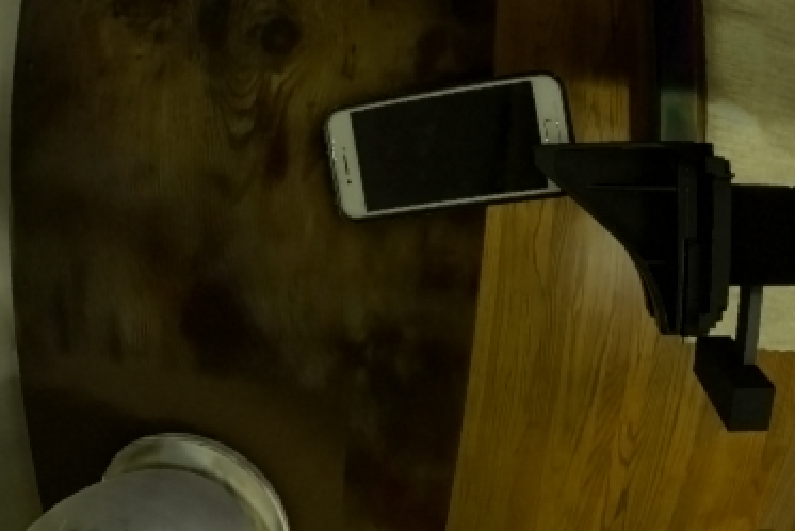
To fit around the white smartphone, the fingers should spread 70 millimeters.
